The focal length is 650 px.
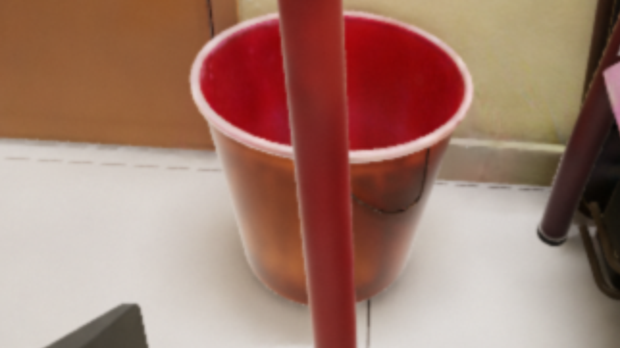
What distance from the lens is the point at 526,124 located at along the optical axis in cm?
96.9

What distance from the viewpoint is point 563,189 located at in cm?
87.1

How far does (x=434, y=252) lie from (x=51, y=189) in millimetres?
579

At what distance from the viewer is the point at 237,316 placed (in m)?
0.88

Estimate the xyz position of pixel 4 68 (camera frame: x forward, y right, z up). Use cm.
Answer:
(99.7, -42.9, 15.4)

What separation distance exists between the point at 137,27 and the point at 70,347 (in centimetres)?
87.8

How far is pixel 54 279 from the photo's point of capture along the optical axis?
926 mm

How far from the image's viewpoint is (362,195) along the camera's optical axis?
27.62 inches

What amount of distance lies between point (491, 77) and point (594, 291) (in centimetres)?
34.4

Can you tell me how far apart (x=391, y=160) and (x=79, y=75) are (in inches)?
21.35

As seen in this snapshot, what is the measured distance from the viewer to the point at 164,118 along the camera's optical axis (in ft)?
3.41

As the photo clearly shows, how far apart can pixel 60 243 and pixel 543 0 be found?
741 millimetres

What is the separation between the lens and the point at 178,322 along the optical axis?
2.881ft

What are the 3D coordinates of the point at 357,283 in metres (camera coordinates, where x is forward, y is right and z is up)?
(0.840, 0.063, -0.140)

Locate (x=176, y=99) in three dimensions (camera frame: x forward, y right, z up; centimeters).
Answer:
(100.9, -19.6, 11.4)

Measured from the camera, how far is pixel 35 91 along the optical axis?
102.4 centimetres

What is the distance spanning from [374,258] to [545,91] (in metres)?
0.37

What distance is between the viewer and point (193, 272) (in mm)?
932
